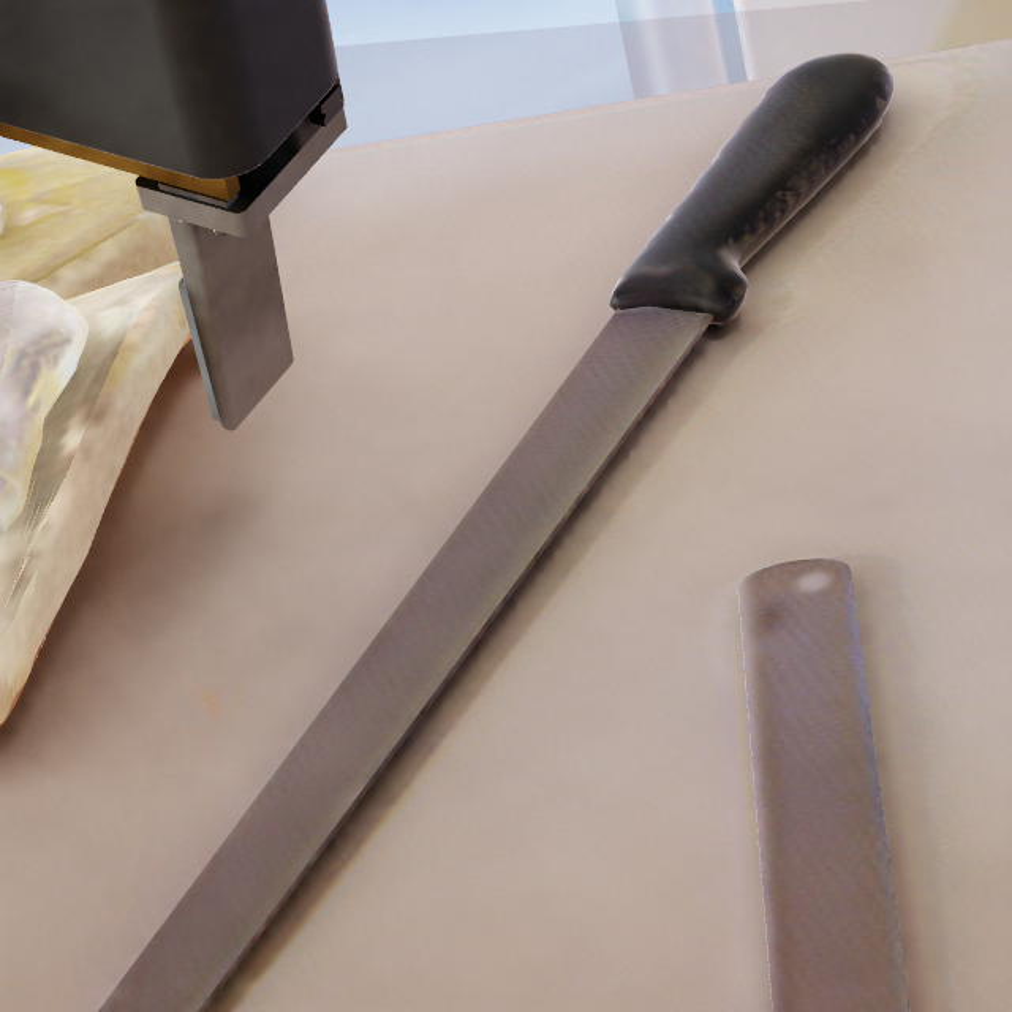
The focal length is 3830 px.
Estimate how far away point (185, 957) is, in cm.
67.7
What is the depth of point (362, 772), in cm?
71.4
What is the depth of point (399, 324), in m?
0.882
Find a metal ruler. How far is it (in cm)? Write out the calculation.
Position in the image: (823, 816)
Opposite edges: (754, 793), (878, 783)
Size in pixels = √((878 − 754)² + (793 − 783)²) = 124 px
Actual size ≈ 2.2 cm
Depth = focal length × actual size / size in pixels = 3830 × 2.2 / 124 = 68.0 cm
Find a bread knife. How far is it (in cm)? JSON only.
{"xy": [435, 617], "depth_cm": 75.5}
